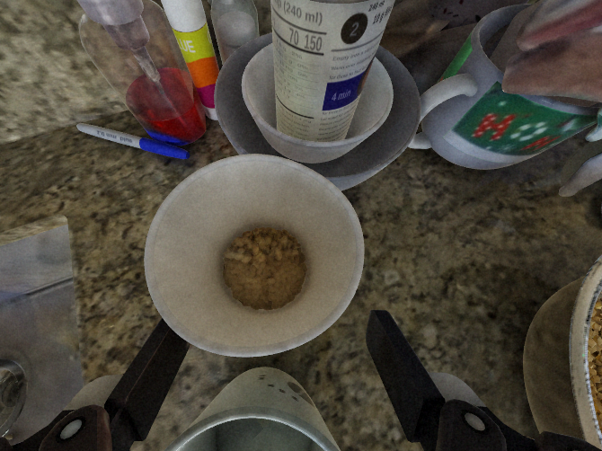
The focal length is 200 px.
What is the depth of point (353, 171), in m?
0.205
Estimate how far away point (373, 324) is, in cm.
9.0
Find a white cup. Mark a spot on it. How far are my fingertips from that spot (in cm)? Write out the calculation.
Where the fingertips would meet: pixel (278, 308), depth ~ 10.8 cm
White cup: pixel (195, 287), depth ~ 10.9 cm
Ahead = object depth - fingertip depth = 10.9 - 10.8 = 0.1 cm
Right of the fingertips ~ -4.5 cm
Down from the fingertips ~ -1.0 cm
Total distance = sqrt(ahead**2 + right**2 + down**2) = sqrt(0.1**2 + (-4.5)**2 + (-1.0)**2) = 4.6 cm
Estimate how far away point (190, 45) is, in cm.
17.0
